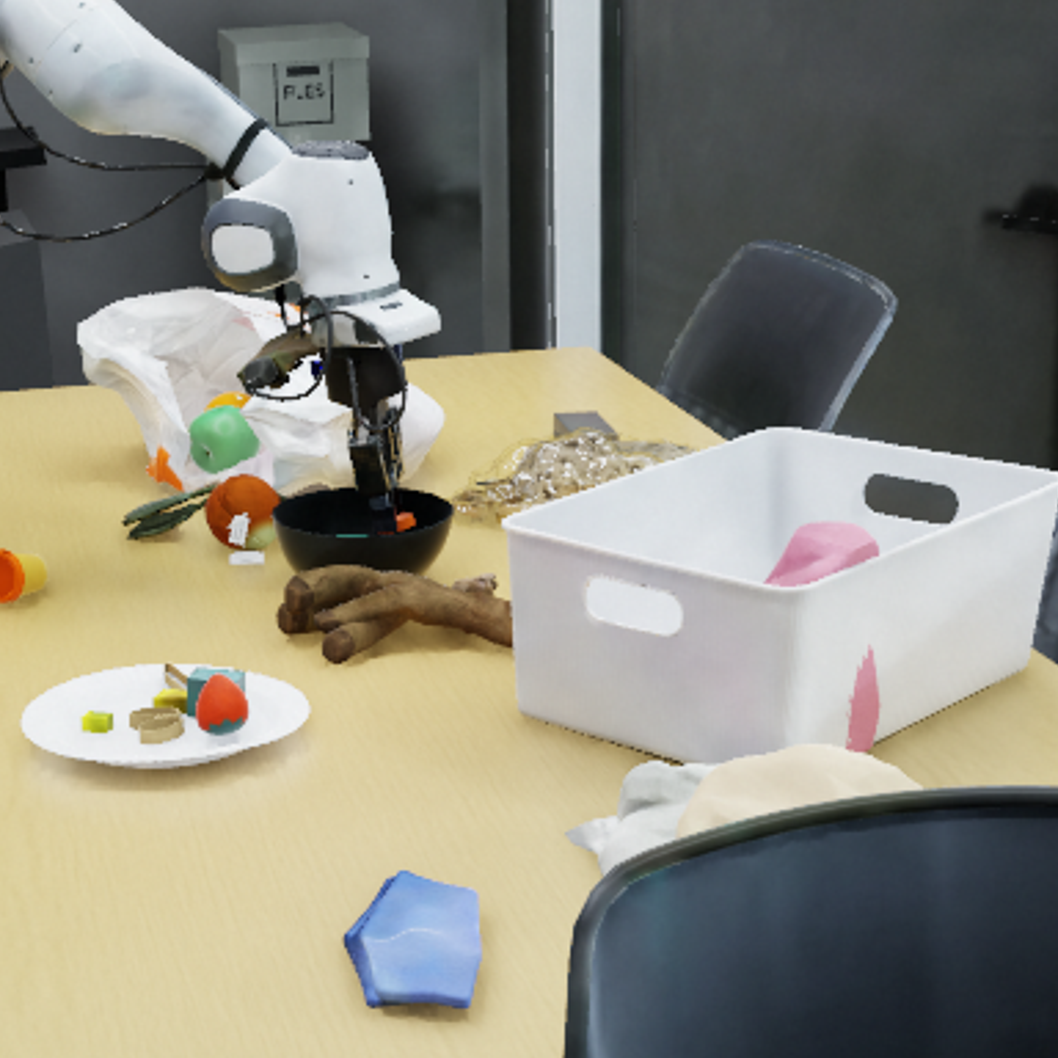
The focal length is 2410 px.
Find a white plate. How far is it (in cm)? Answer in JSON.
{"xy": [271, 720], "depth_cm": 190.9}
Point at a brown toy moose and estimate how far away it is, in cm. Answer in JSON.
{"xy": [359, 593], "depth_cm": 210.1}
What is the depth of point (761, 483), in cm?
209.3
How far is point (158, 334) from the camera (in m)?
2.722
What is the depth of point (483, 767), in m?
1.805
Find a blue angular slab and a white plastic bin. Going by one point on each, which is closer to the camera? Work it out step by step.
Blue angular slab: at (406, 929), depth: about 150.6 cm
White plastic bin: at (690, 659), depth: about 174.5 cm
Comparison: 150.6 < 174.5
Closer: blue angular slab
